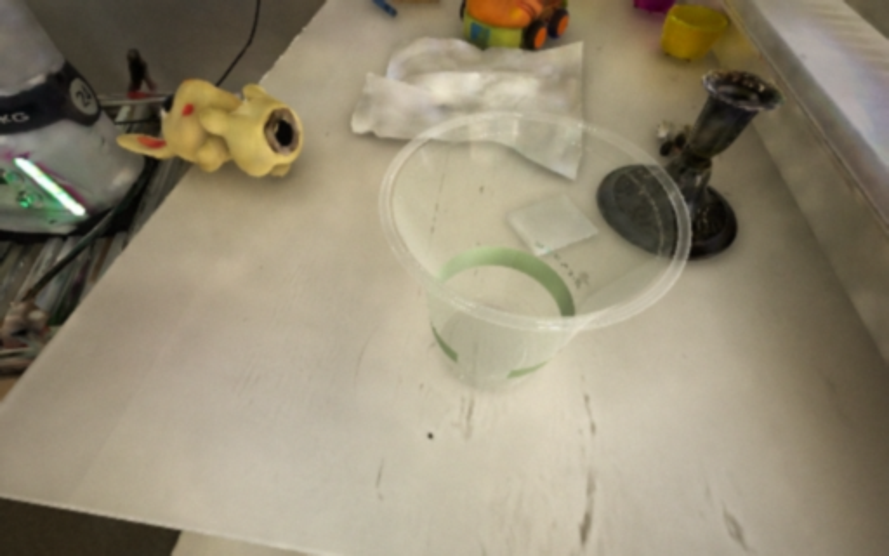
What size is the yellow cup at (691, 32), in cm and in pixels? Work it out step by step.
True span ≈ 5.3 cm
Edges: (664, 24), (716, 40)
Span in the image = √((716 - 664)² + (40 - 24)²) = 54 px
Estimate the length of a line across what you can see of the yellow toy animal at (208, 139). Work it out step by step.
True span ≈ 5.7 cm
Edges: (206, 170), (213, 86)
Span in the image = √((213 - 206)² + (170 - 86)²) = 84 px
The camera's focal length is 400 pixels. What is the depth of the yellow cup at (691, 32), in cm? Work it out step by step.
Depth = focal length · true span / span in the image = 400 · 5.3 / 54 = 39.3 cm
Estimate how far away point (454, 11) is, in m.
0.469
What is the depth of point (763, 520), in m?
0.170
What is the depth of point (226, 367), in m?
0.201
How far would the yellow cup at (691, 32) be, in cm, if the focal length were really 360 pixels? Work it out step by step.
Depth = focal length · true span / span in the image = 360 · 5.3 / 54 = 35.3 cm
